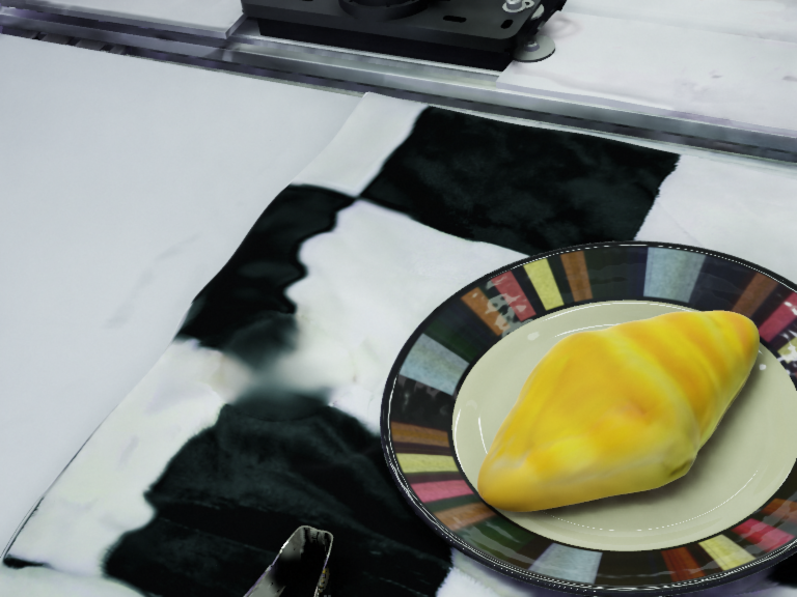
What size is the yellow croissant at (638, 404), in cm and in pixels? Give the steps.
Real size ≈ 12.1 cm
Opposite edges: (495, 436), (744, 382)
Apparent size = sqrt((744 - 495)^2 + (436 - 382)^2) = 255 px
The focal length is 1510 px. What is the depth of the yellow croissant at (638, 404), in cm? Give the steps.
Depth = focal length * real size / apparent size = 1510 * 12.1 / 255 = 71.7 cm
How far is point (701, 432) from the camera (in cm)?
66.7
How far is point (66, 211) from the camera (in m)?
0.906
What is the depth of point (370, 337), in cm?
77.2
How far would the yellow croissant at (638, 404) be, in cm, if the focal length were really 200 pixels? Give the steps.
Depth = focal length * real size / apparent size = 200 * 12.1 / 255 = 9.5 cm
